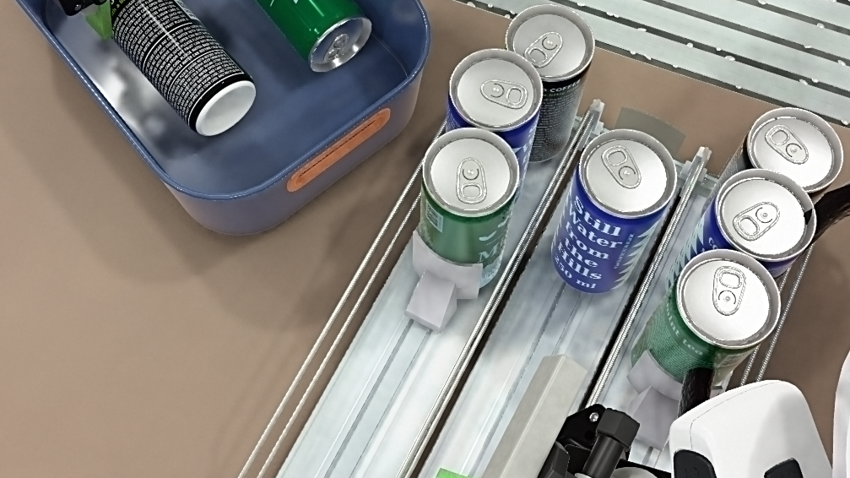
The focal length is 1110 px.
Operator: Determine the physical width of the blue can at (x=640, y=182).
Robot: 2.0 inches
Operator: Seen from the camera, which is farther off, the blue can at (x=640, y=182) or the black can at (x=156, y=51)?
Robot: the black can
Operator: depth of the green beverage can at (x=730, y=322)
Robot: 22.1 inches
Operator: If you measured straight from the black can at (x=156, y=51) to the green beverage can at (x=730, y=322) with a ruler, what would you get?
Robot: 15.5 inches
